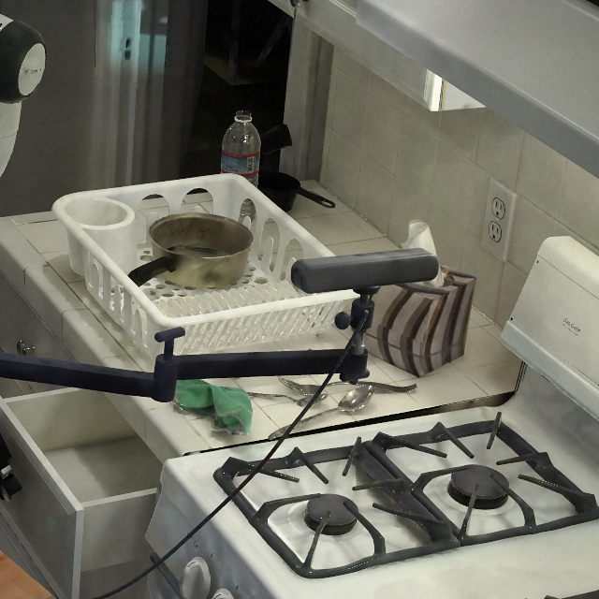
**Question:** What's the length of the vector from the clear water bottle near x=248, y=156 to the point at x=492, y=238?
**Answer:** 0.46 m

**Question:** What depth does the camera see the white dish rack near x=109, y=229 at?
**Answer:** 2.92 m

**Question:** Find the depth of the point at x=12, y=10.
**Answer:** 4.09 m

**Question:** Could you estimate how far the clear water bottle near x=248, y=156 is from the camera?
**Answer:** 3.15 m

